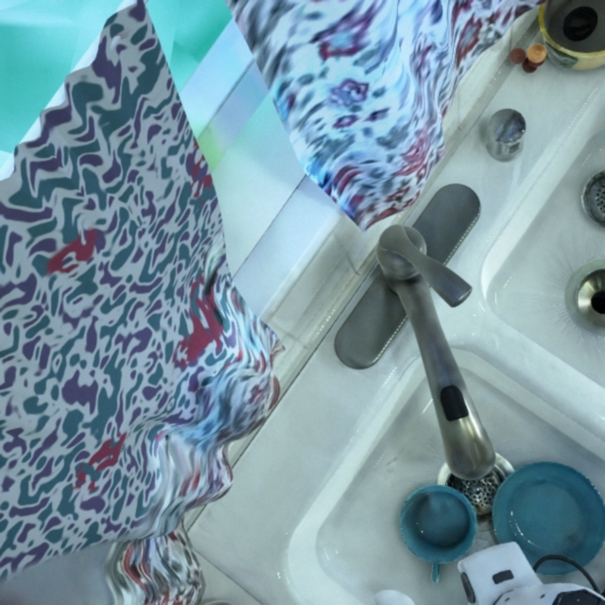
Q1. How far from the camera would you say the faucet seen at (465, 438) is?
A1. Estimated at 90.0 cm.

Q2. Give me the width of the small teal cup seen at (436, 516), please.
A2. It's about 10.1 cm across.

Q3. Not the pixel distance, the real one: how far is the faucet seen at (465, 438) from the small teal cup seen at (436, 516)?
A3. It comes to 40.7 cm.

